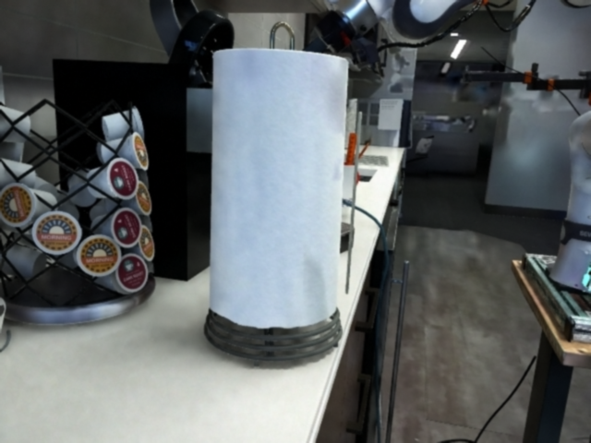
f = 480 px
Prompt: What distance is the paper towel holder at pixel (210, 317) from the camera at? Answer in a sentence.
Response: From the lens, the paper towel holder at pixel (210, 317) is about 55.1 cm away.

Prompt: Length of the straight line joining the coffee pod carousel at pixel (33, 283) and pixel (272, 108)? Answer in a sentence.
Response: A straight line from the coffee pod carousel at pixel (33, 283) to pixel (272, 108) would be 42.9 cm long.

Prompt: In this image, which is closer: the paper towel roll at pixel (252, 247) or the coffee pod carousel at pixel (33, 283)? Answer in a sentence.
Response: Between the coffee pod carousel at pixel (33, 283) and the paper towel roll at pixel (252, 247), the nearer to the camera turns out to be the paper towel roll.

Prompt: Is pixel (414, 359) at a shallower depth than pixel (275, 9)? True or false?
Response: False

